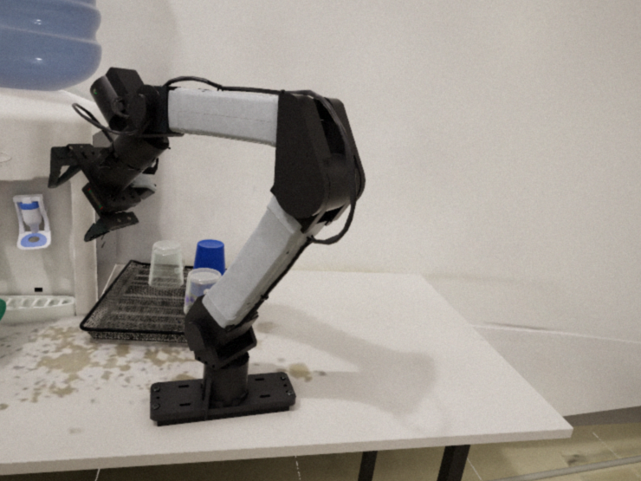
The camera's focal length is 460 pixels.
(1) how far away is the plain clear glass mug at (161, 263) from the camera in this shot
Roughly is fine. Tell me briefly.
Solution: The camera is separated from the plain clear glass mug at (161, 263) by 96 centimetres.
(2) I'd like the distance from the camera to the black mesh tray at (162, 332). Roughly is fine. Tell me briefly.
Solution: The z-distance from the camera to the black mesh tray at (162, 332) is 77 centimetres.
(3) By what amount is point (467, 283) deeper than the white drip tray at (49, 310)? Roughly is fine. Tell me briefly.
Solution: The depth of point (467, 283) exceeds that of the white drip tray at (49, 310) by 50 centimetres.
(4) Relative to the camera, is point (347, 349) nearer than point (531, 233)?
Solution: Yes
(5) Please give distance of the black mesh tray at (162, 332) from point (347, 349). Roughly is fine. Tell me briefly.
Solution: The black mesh tray at (162, 332) and point (347, 349) are 33 centimetres apart.
(6) Is point (92, 480) more in the foreground than point (473, 81)?
Solution: No
